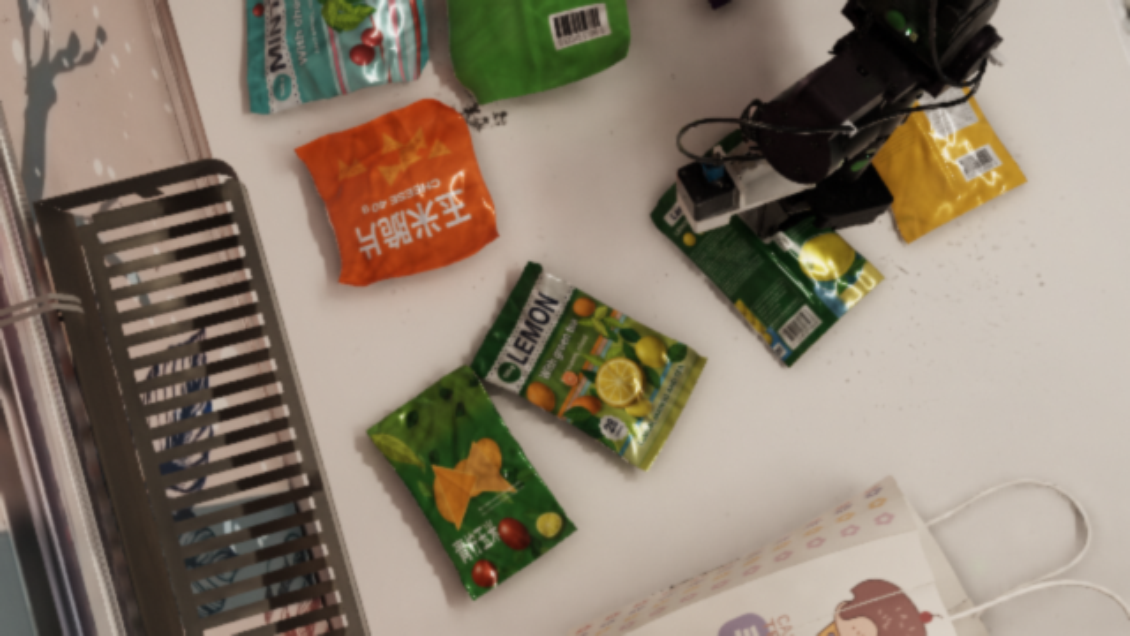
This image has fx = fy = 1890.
Question: Next: overall length of the green snack bag @ (574,331). (Unit: meters) Number only.
Answer: 0.16

Question: Now find how far the dark hanging basket @ (140,560) is from the white paper bag @ (864,585). (Unit: meters) Number only.
Answer: 0.46

Question: Which has the larger distance to the camera, the white paper bag @ (864,585) or the orange snack bag @ (385,193)?
Answer: orange snack bag

Question: To pick up the green snack bag @ (574,331), how wide is it across? (Unit: meters) Number only.
Answer: 0.09

Question: What's the orange snack bag @ (385,193)'s width? (Unit: meters) Number only.
Answer: 0.12

Question: Please identify which of the dark hanging basket and the green snack bag @ (574,331) is nearest the camera.
Answer: dark hanging basket

